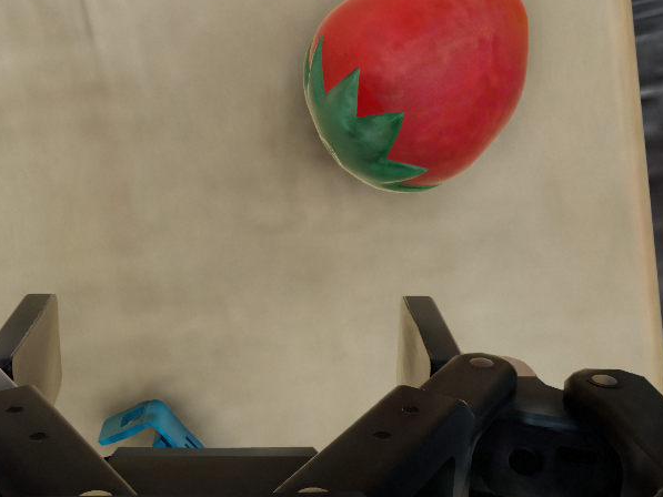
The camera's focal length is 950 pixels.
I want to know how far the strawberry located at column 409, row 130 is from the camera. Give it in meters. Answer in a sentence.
In this image, the depth of the strawberry located at column 409, row 130 is roughly 0.186 m.
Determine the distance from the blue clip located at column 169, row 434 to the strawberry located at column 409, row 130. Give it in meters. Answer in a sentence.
Taking depth into account, the blue clip located at column 169, row 434 and the strawberry located at column 409, row 130 are 0.099 m apart.
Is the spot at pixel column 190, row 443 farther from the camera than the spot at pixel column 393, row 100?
Yes
